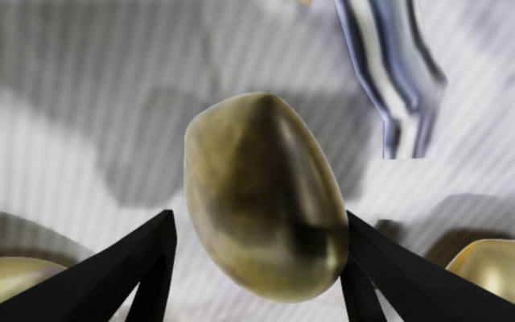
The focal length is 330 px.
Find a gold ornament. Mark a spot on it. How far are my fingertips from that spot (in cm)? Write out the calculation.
Where the fingertips would meet: pixel (255, 223), depth ≈ 11.7 cm
Gold ornament: pixel (245, 150), depth ≈ 9.0 cm
Ahead = object depth - fingertip depth = 9.0 - 11.7 = -2.7 cm
Right of the fingertips ≈ -0.3 cm
Down from the fingertips ≈ -2.5 cm
Straight-line distance = √(ahead² + right² + down²) = √((-2.7)² + (-0.3)² + (-2.5)²) = 3.7 cm
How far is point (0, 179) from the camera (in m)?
0.14
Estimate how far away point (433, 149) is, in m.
0.13
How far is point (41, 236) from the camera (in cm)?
15.2
